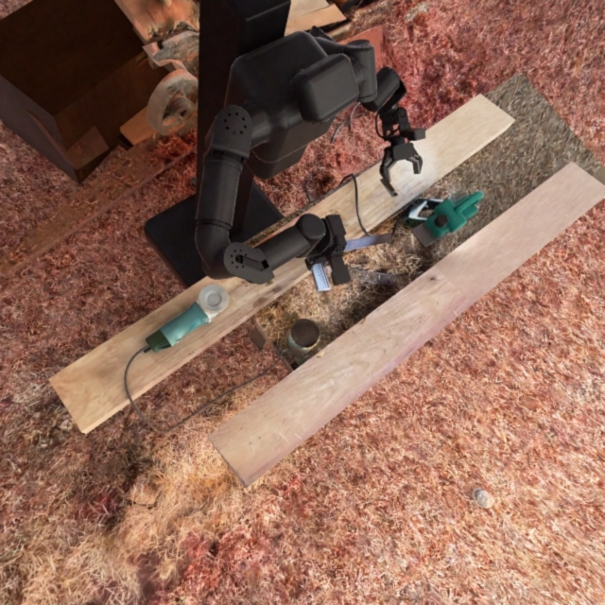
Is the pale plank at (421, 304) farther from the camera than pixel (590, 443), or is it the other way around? pixel (590, 443)
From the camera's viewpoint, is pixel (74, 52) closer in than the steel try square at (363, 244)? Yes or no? no
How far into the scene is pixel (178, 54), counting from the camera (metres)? approx. 2.18 meters
